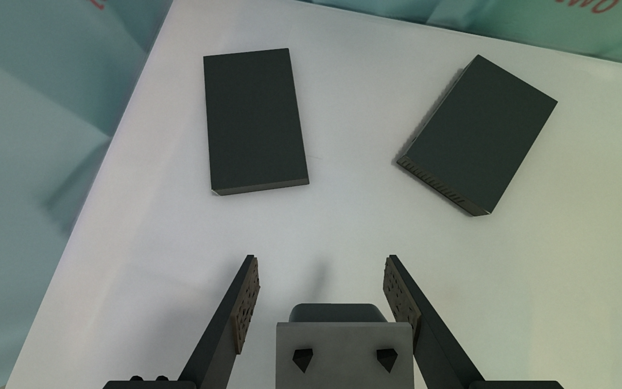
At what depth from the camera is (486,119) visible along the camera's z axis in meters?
0.256

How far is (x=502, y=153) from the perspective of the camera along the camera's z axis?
24.7 centimetres

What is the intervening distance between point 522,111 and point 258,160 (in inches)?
11.37

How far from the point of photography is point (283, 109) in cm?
25.7

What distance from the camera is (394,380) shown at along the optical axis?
0.046 metres

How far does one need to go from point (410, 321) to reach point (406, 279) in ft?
0.068

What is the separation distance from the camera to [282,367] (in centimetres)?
4.7

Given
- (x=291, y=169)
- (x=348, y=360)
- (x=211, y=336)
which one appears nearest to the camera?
(x=348, y=360)

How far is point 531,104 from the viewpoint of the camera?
10.26 inches

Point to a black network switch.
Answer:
(265, 97)

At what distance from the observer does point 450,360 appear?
0.276 feet

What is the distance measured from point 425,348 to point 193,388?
0.089 metres

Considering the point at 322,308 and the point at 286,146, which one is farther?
the point at 286,146

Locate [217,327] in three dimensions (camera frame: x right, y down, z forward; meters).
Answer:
(-0.038, 0.054, 0.097)

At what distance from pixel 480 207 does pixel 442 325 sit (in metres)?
0.182

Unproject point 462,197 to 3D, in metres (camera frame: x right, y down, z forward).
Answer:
(0.153, 0.003, 0.240)

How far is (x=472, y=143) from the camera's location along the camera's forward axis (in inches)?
9.82

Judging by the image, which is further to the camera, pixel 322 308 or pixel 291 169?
pixel 291 169
